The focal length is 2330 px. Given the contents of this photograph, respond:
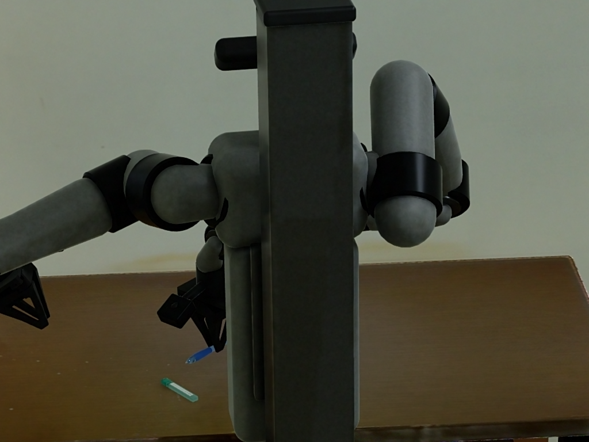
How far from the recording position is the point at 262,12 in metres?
2.71

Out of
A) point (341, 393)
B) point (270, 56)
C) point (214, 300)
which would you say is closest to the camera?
point (270, 56)

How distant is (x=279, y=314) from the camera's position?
2.87m

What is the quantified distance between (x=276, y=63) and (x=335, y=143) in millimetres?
127

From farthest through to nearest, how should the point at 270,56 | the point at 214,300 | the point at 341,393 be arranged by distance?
the point at 214,300 → the point at 341,393 → the point at 270,56

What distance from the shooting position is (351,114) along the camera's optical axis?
2776mm

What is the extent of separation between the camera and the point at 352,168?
280.5 cm

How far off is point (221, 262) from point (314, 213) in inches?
25.07

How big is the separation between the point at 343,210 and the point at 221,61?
0.26m

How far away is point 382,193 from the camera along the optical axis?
2.96 metres

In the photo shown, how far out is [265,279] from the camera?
2.91 metres

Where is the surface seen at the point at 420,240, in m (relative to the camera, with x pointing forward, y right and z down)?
(2.966, 0.160, 0.025)

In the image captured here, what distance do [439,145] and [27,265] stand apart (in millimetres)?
683

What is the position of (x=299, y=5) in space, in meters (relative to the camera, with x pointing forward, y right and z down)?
(2.723, 0.006, -0.252)

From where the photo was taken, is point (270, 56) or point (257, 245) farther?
point (257, 245)

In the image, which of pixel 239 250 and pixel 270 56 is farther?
pixel 239 250

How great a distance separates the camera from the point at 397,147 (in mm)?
2982

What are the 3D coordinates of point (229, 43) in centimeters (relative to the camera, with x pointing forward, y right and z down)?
(291.3, -8.2, -22.2)

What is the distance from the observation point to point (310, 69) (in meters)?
2.74

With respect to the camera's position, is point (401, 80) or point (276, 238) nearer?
point (276, 238)

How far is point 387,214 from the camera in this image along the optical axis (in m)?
2.95

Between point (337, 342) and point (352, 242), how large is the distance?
0.14m

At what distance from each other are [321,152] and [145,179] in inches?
10.72
